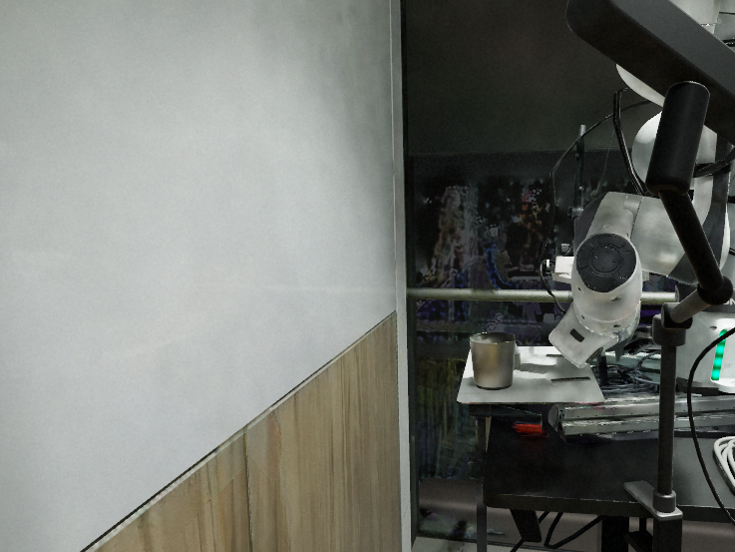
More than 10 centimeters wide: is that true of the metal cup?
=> no
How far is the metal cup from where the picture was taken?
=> 89.0 centimeters
